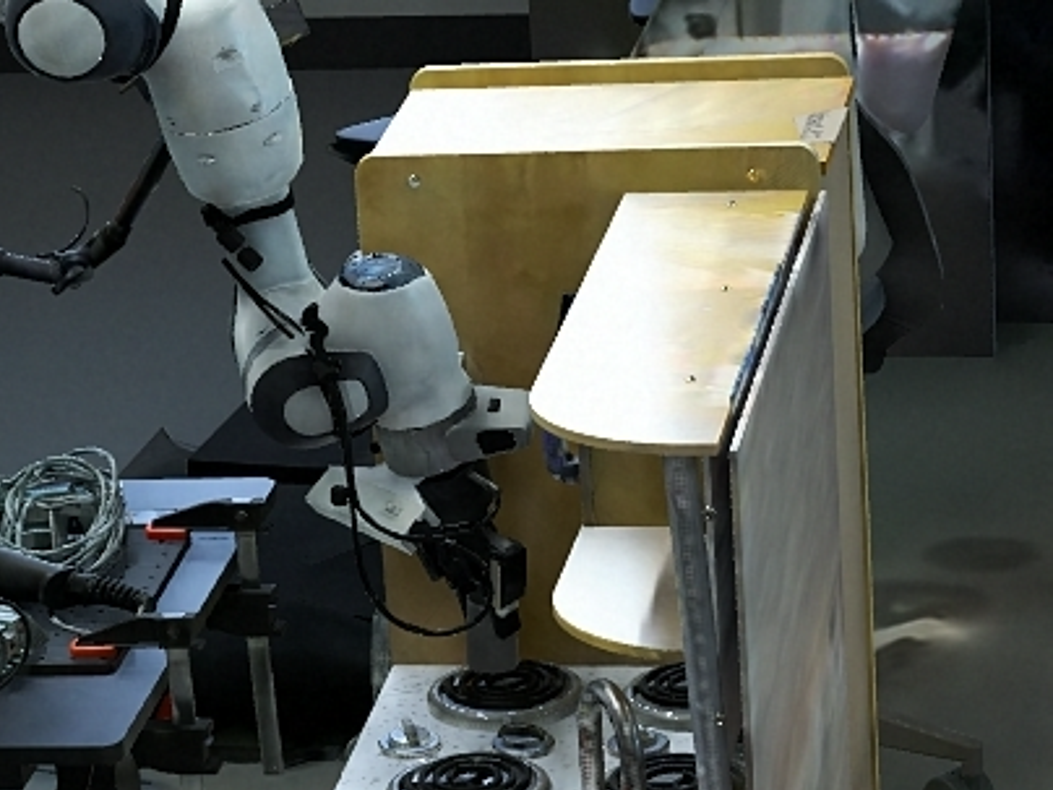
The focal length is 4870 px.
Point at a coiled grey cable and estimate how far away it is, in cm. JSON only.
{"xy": [27, 481], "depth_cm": 411.8}
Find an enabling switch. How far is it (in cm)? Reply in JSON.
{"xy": [53, 590], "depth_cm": 395.0}
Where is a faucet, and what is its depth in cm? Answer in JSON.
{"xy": [592, 760], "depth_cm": 368.1}
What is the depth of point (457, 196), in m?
4.05
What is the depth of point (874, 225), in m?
5.09
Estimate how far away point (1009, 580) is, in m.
5.83
